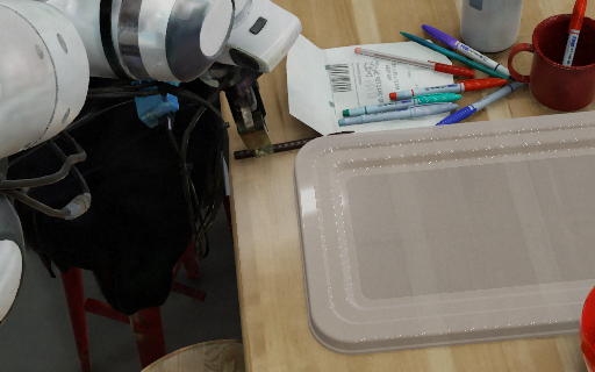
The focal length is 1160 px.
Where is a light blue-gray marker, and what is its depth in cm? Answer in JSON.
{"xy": [384, 117], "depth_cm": 134.9}
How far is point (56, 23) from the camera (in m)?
0.823
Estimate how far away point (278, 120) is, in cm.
136.8
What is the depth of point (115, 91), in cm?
105.2
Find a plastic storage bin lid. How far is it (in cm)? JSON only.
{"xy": [421, 269], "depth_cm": 121.4}
